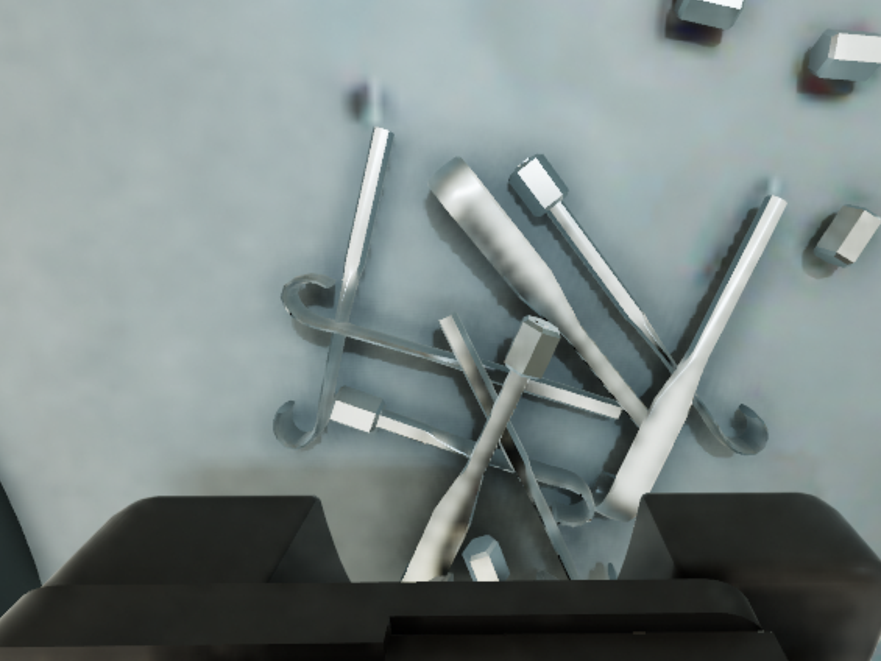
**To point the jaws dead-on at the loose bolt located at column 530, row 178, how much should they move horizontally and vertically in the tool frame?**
Right 1.0cm, then up 11.6cm

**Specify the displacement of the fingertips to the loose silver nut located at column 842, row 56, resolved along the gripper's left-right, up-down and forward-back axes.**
Right 8.5cm, then up 14.3cm, then forward 2.3cm

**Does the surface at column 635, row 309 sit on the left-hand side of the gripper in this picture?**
No

